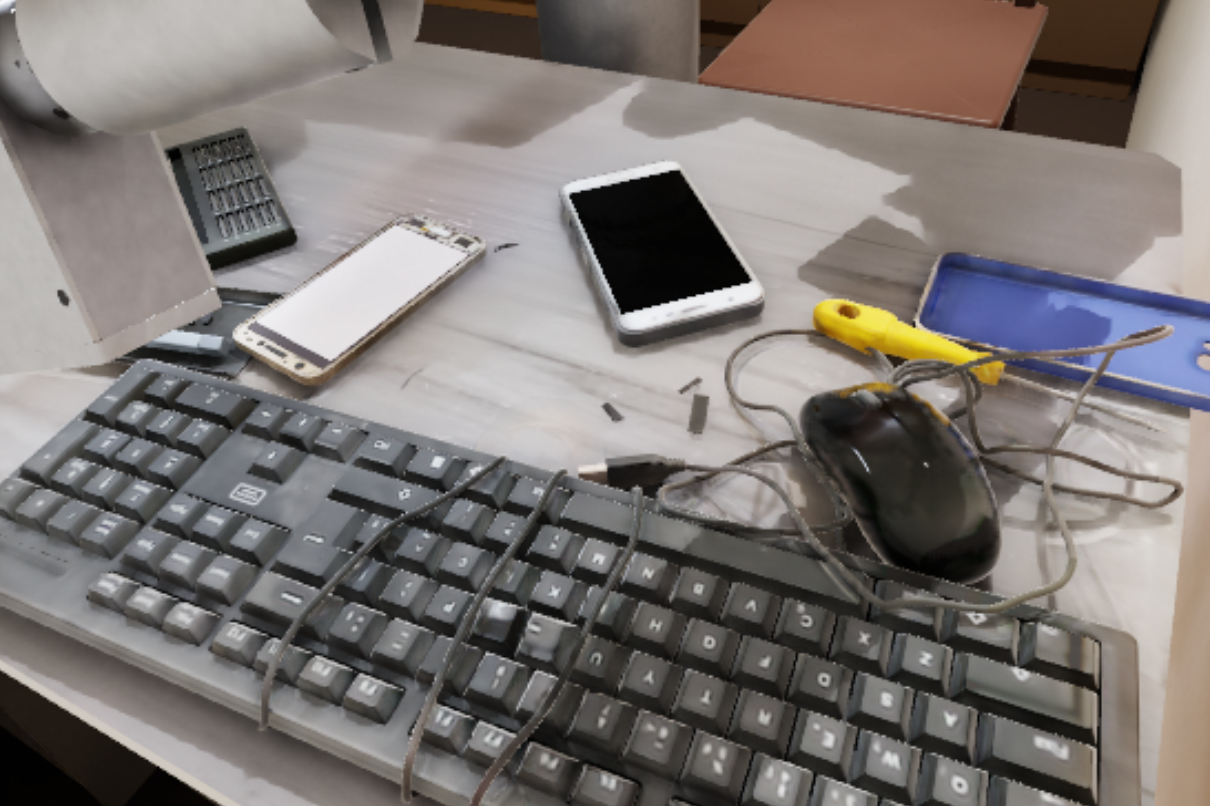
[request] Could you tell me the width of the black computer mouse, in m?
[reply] 0.052 m
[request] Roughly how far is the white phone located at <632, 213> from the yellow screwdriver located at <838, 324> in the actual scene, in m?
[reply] 0.145 m
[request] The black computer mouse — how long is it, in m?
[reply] 0.093 m
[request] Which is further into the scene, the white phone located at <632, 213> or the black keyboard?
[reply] the white phone
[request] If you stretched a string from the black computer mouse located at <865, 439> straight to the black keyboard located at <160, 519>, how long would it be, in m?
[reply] 0.279 m
